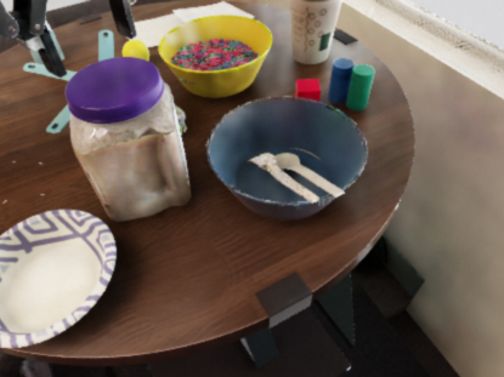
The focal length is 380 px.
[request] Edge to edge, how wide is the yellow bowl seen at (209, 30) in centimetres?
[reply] ~15.9 cm
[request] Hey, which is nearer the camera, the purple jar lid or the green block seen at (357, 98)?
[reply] The purple jar lid
